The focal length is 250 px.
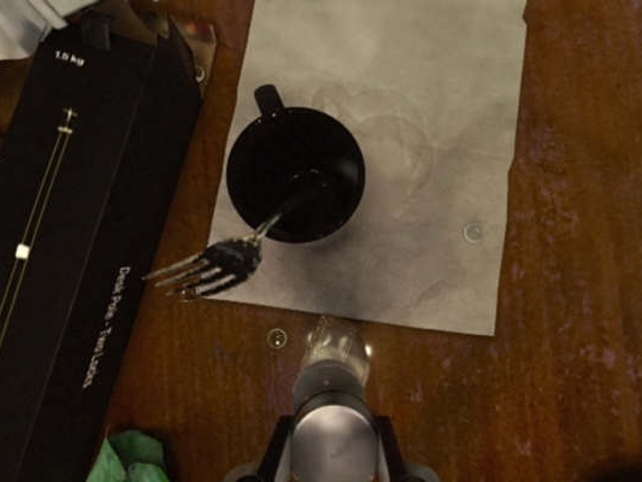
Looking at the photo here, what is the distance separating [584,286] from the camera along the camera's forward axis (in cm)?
22.2

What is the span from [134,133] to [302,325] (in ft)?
0.675

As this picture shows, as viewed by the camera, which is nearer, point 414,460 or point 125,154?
point 125,154

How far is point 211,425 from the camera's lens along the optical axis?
24.6 cm

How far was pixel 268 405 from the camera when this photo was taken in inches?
9.55

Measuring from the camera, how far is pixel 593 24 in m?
0.234

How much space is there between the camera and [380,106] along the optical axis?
0.809 feet

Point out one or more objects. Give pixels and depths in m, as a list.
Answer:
- fork (225, 257): 0.130 m

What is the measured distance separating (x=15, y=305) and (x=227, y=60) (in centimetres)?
26.3

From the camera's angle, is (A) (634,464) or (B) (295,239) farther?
(A) (634,464)

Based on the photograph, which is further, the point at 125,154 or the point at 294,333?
the point at 294,333

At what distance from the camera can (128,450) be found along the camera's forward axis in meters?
0.244

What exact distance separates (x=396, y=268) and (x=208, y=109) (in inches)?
9.59

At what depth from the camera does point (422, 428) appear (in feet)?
0.752

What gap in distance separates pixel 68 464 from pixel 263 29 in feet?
1.400

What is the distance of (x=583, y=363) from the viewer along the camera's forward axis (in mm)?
219

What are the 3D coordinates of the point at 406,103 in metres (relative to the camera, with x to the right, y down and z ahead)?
(0.087, -0.137, 0.244)

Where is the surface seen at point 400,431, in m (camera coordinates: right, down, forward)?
(0.077, 0.180, 0.231)
